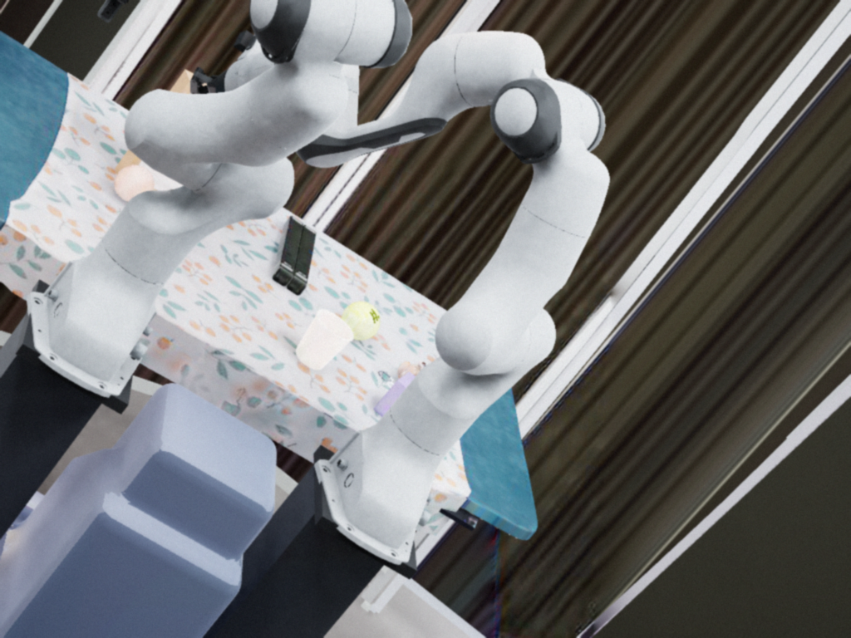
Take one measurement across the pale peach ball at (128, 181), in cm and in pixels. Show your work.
Actual size ≈ 6.6 cm
Endpoints: (115, 188), (151, 172)
Apparent size = √((151 − 115)² + (188 − 172)²) = 39 px
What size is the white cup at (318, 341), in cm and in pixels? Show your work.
Actual size ≈ 10.2 cm
Endpoints: (300, 360), (341, 319)
Apparent size = √((341 − 300)² + (360 − 319)²) = 58 px
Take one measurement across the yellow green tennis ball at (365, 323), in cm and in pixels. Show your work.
Actual size ≈ 6.9 cm
Endpoints: (352, 303), (373, 336)
Apparent size = √((373 − 352)² + (336 − 303)²) = 39 px
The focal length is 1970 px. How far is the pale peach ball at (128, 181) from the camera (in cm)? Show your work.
Depth = focal length × actual size / apparent size = 1970 × 6.6 / 39 = 333.4 cm
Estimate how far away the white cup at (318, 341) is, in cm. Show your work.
Depth = focal length × actual size / apparent size = 1970 × 10.2 / 58 = 346.4 cm
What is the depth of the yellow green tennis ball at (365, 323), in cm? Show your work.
Depth = focal length × actual size / apparent size = 1970 × 6.9 / 39 = 348.5 cm
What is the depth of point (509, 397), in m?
3.747
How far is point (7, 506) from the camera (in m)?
2.896
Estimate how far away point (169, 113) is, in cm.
264.9
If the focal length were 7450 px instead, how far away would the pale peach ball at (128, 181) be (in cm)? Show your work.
Depth = focal length × actual size / apparent size = 7450 × 6.6 / 39 = 1260.8 cm
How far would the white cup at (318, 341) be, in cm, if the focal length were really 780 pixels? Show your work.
Depth = focal length × actual size / apparent size = 780 × 10.2 / 58 = 137.2 cm
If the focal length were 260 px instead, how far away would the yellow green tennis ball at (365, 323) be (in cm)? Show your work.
Depth = focal length × actual size / apparent size = 260 × 6.9 / 39 = 46.0 cm
